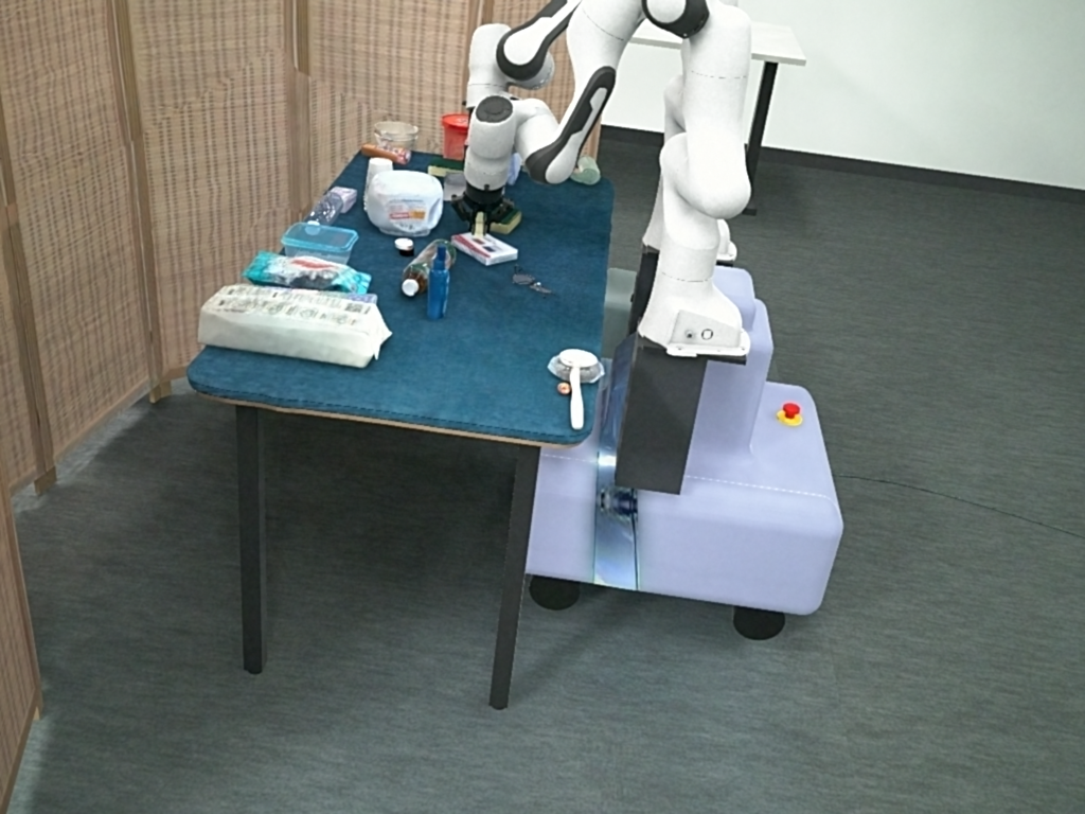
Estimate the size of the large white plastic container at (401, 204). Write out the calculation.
Actual size ≈ 17.0 cm
Edges: (366, 204), (442, 204)
Apparent size = 442 - 366 = 76 px
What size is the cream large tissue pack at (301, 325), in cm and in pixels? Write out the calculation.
Actual size ≈ 32.9 cm
Edges: (200, 311), (386, 338)
Apparent size = √((386 - 200)² + (338 - 311)²) = 188 px
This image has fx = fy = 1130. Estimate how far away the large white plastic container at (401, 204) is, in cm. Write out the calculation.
Depth = focal length · actual size / apparent size = 1130 · 17.0 / 76 = 252.8 cm
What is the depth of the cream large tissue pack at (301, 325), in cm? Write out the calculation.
Depth = focal length · actual size / apparent size = 1130 · 32.9 / 188 = 197.8 cm
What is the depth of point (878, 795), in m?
2.270
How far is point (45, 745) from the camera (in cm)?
214.9
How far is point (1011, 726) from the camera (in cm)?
248.5
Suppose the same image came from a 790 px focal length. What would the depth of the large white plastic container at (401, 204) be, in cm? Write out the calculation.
Depth = focal length · actual size / apparent size = 790 · 17.0 / 76 = 176.7 cm
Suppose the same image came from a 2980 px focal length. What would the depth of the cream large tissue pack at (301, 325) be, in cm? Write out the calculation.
Depth = focal length · actual size / apparent size = 2980 · 32.9 / 188 = 521.5 cm
